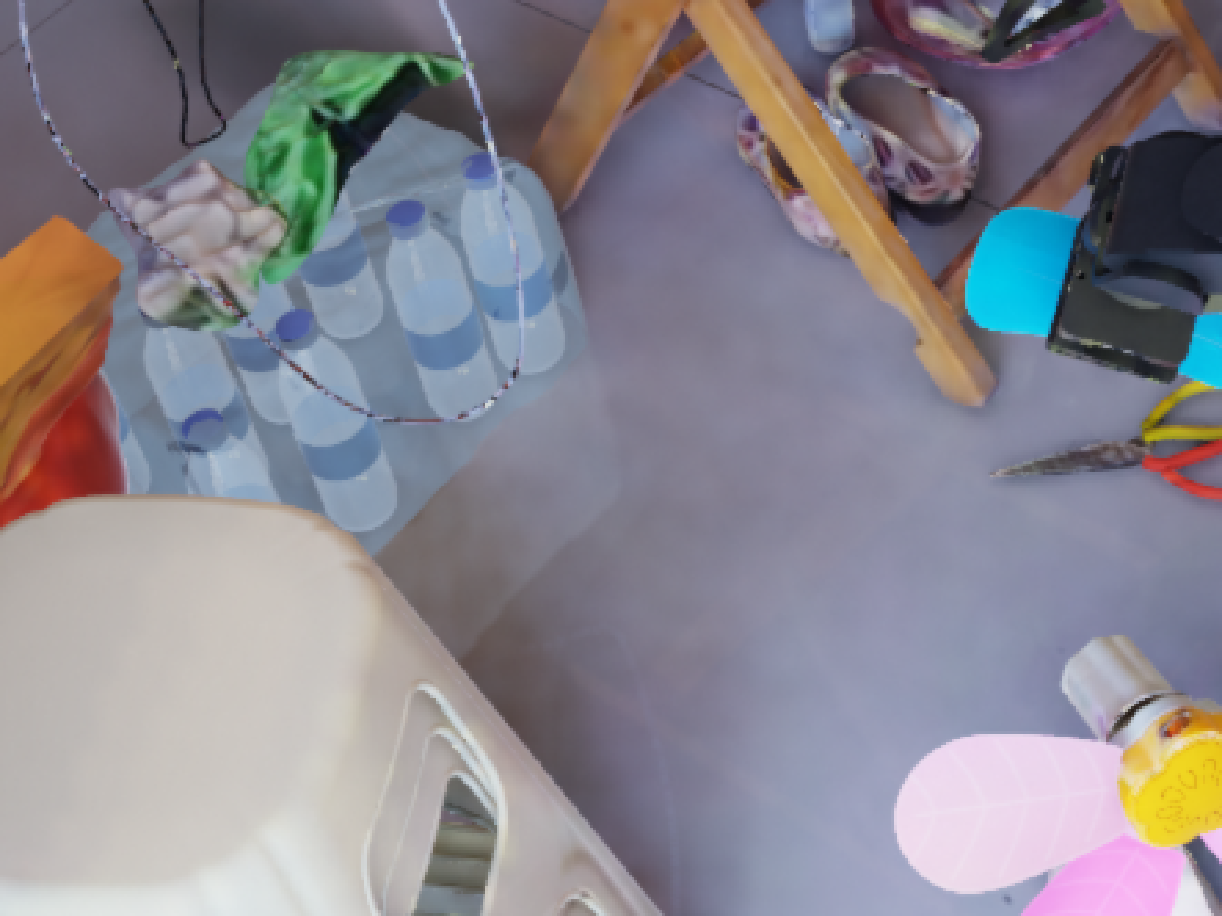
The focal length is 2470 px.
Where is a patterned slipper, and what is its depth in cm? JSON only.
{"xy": [939, 142], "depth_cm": 197.6}
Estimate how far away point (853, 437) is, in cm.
178.0
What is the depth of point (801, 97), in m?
1.684
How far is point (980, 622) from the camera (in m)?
1.648
